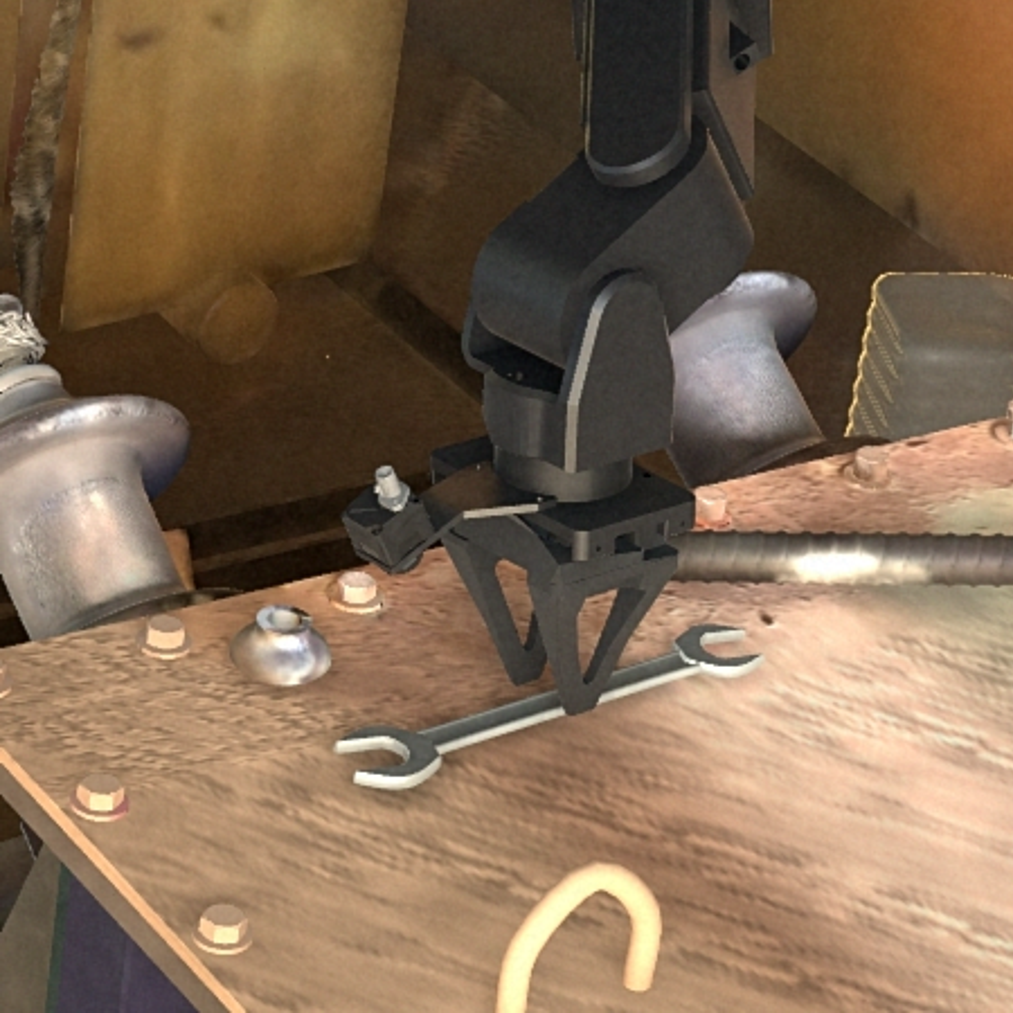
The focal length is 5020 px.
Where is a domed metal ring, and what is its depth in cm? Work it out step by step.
Position in the image: (278, 660)
Edge pixels: (229, 644), (328, 644)
Span in pixels = 328 − 229 = 99 px
True span ≈ 4.1 cm
Depth = focal length × true span ÷ span in pixels = 5020 × 4.1 ÷ 99 = 207.9 cm
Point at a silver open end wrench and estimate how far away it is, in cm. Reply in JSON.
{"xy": [424, 750], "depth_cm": 206.6}
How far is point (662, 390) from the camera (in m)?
2.046
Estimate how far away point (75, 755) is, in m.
2.038
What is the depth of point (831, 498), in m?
2.320
